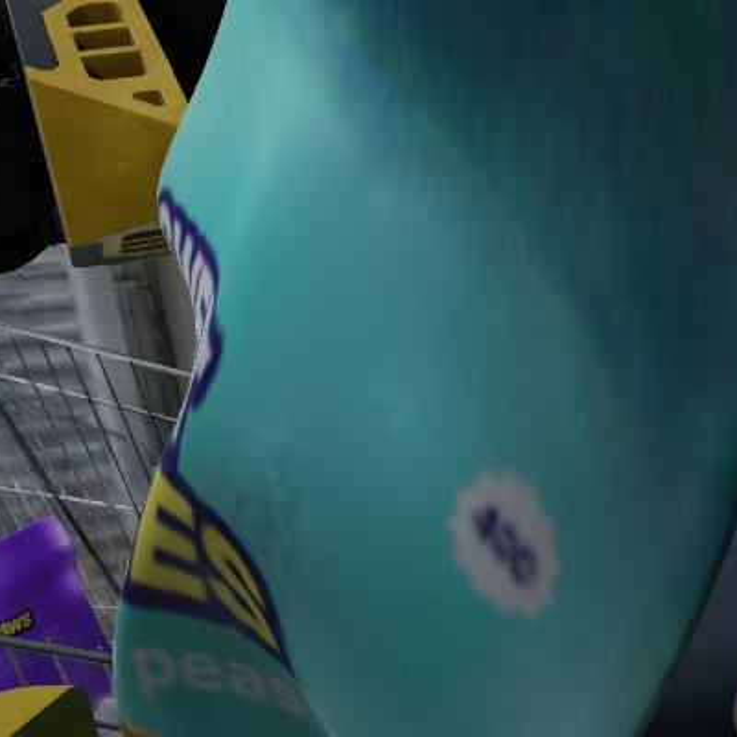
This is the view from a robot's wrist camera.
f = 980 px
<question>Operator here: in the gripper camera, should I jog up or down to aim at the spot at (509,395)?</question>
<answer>up</answer>
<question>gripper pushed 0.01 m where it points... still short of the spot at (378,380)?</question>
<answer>Yes.</answer>
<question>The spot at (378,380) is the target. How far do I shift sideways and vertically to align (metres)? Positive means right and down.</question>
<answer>-0.014, -0.025</answer>
